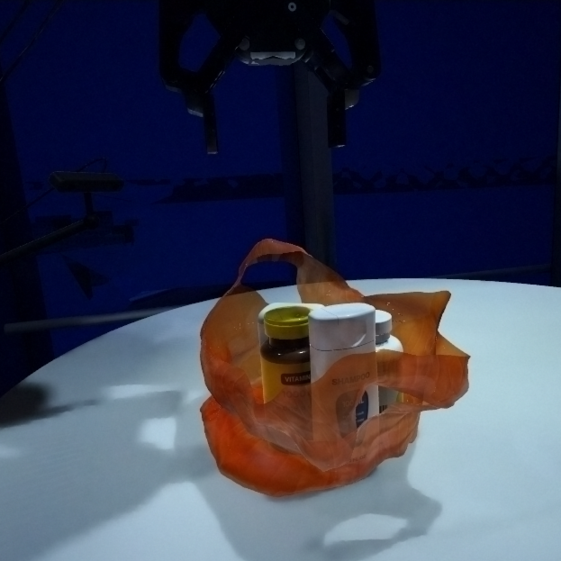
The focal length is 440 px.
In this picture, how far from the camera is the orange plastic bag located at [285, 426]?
25.6 cm
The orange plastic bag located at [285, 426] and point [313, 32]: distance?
25.0 cm
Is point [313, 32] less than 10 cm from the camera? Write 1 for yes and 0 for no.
0
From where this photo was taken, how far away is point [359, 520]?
27.4 cm
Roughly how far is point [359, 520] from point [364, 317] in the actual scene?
12.5 cm
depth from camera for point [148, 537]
27.2 cm
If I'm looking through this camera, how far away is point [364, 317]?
29.2 cm
